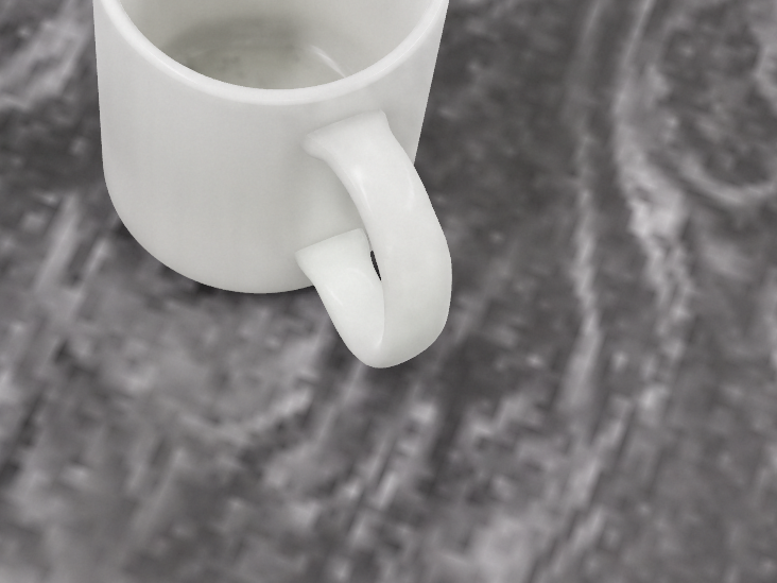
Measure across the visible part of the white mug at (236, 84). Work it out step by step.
Actual size ~ 7.7 cm
Edge pixels: (97, 83), (430, 86)
Size in the image = sqrt((430 - 97)**2 + (86 - 83)**2) = 333 px
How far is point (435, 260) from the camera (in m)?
0.508
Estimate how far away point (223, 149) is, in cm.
51.7
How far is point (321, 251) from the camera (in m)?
0.560
